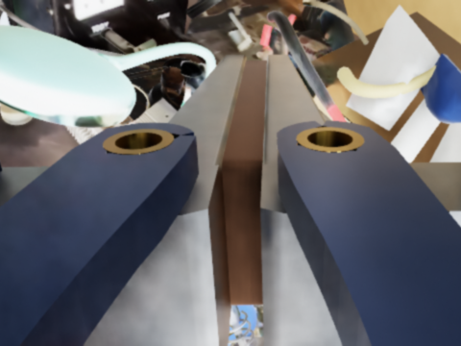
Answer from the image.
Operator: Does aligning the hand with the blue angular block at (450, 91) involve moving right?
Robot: Yes
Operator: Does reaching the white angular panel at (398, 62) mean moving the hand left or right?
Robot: Right!
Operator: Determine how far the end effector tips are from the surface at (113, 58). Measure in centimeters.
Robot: I'd put it at 26 cm.
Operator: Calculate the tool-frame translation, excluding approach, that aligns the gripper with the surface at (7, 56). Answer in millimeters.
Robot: The in-plane displacement from the gripper axis to the surface at (7, 56) amounts to 135 mm to the left and 18 mm down.
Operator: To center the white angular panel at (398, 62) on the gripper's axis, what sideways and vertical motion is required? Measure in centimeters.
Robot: It's 13 cm to the right and 7 cm down in the gripper's frame.
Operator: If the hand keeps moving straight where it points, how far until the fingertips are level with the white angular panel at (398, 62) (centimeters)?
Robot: Around 38 cm to go.
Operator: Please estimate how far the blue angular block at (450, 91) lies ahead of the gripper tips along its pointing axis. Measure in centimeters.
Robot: 31 cm in the pointing direction.
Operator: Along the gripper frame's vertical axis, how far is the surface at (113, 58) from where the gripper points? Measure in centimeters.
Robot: The up/down move of the end effector in its own frame that lines it up with the surface at (113, 58) is 4 cm down.
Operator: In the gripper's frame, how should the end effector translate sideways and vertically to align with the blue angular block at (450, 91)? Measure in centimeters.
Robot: The in-plane displacement from the gripper axis to the blue angular block at (450, 91) amounts to 17 cm to the right and 8 cm down.
